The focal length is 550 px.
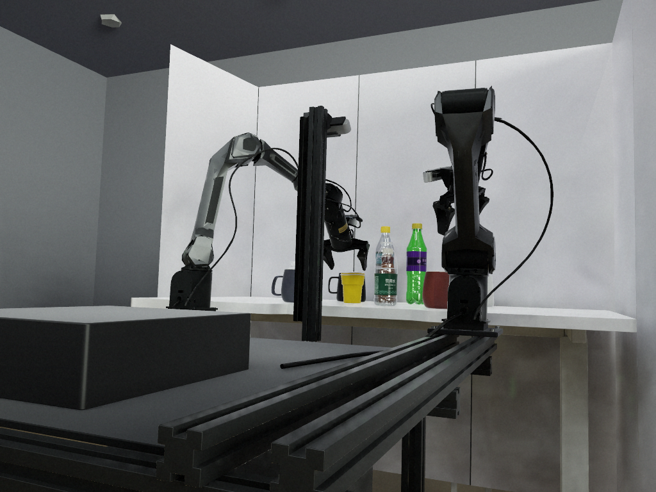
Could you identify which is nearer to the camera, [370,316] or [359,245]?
[370,316]

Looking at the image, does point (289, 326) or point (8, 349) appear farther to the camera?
point (289, 326)

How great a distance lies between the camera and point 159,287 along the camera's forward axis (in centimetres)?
168.8

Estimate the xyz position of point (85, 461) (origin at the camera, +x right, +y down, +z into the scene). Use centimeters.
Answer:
(-14.8, 13.1, 33.3)

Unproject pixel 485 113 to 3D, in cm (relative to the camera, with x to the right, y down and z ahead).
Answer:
(25.6, -21.6, 89.0)

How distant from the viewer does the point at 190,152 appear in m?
1.805

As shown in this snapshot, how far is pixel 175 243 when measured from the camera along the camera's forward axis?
5.729ft

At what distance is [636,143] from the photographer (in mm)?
1215

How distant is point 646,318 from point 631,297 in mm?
136

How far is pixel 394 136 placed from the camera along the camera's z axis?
73.95 inches

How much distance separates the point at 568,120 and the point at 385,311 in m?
0.910

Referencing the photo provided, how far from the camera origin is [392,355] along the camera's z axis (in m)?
0.663

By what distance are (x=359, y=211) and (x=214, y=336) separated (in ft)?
4.384

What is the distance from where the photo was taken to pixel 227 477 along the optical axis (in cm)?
31.6

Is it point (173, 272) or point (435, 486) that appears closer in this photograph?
point (173, 272)

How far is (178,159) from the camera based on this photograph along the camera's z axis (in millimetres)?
1761

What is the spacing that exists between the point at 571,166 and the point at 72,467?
163.6cm
